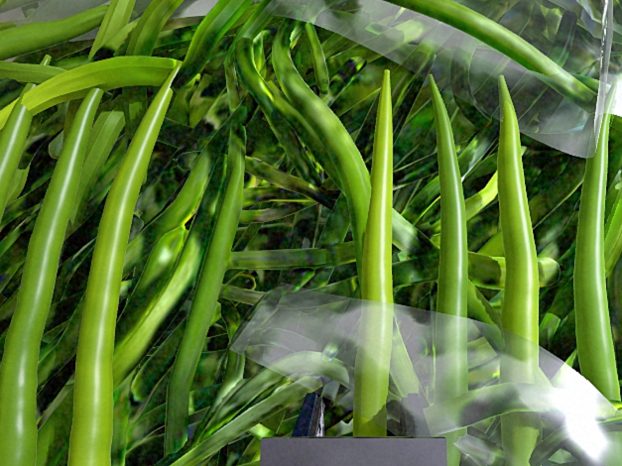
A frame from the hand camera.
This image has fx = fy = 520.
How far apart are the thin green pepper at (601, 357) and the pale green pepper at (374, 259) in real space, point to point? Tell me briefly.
About 8.9cm.
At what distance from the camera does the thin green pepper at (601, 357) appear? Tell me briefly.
Around 17.7cm.
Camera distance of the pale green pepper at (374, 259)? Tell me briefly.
Looks like 19.4cm.
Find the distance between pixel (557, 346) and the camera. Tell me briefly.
It's 20.8cm away.
